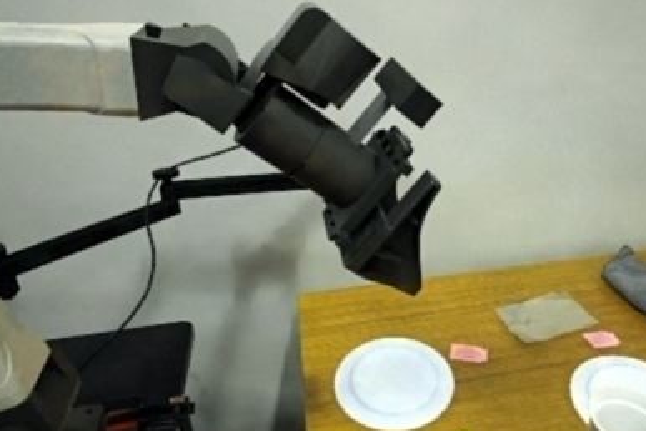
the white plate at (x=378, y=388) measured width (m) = 0.187
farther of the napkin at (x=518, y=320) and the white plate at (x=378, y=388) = napkin
